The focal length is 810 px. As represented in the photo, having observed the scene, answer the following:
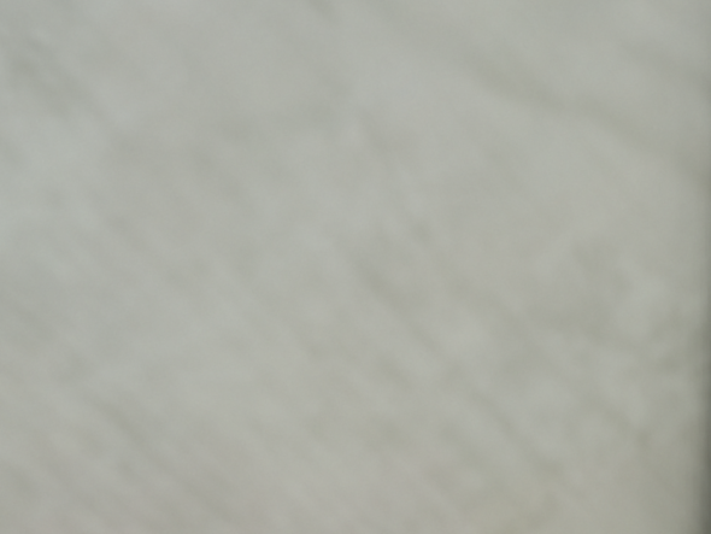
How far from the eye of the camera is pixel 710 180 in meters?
0.106

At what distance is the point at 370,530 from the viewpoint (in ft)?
0.393

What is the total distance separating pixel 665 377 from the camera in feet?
0.371

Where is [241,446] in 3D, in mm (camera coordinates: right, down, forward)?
(-17, 26, 116)

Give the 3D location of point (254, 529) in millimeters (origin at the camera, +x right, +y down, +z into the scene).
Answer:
(-15, 40, 120)

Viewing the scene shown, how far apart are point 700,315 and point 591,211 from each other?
22 mm

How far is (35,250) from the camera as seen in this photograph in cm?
10.8

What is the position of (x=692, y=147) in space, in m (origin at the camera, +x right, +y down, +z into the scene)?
(0.043, -0.015, 0.104)

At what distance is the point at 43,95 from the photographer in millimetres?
103

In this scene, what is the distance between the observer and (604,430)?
0.115 metres

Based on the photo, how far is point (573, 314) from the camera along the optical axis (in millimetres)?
110

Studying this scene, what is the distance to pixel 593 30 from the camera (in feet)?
0.331

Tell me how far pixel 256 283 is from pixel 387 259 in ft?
0.059

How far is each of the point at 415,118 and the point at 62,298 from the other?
0.052m

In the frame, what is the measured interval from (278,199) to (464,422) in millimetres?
41

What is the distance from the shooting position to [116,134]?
0.341ft
